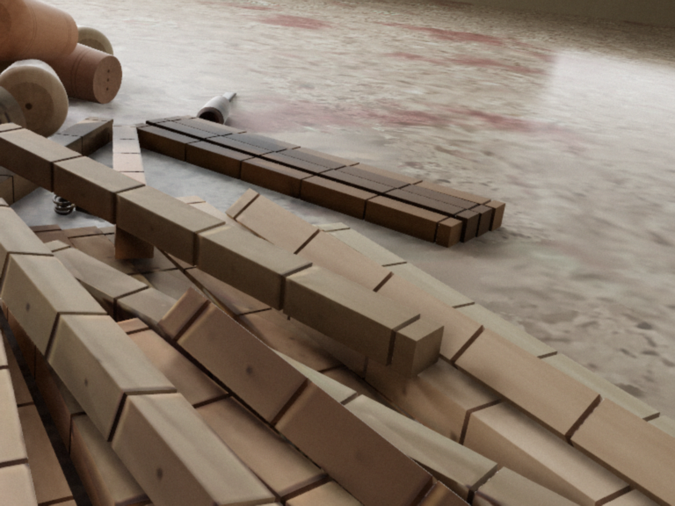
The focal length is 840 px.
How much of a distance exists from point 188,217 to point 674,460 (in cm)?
26.1

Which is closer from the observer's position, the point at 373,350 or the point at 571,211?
the point at 373,350

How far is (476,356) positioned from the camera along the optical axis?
36.1 cm

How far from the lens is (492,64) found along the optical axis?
5.337ft

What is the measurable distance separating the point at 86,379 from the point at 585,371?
24.6 centimetres

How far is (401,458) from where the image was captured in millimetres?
278

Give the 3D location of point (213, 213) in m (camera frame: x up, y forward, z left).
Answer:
(0.024, 0.516, 0.077)

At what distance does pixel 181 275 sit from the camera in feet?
1.56

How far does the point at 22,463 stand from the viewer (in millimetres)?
276

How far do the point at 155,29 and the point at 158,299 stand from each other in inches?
48.69

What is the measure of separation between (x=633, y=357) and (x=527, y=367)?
0.575 feet

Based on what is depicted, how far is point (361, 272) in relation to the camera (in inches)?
16.77

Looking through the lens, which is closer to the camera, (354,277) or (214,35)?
(354,277)

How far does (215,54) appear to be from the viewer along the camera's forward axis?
4.397ft

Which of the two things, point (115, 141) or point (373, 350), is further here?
point (115, 141)

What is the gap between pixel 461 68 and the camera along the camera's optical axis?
59.89 inches

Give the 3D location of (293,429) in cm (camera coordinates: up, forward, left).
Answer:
(-6.3, 29.7, 1.5)
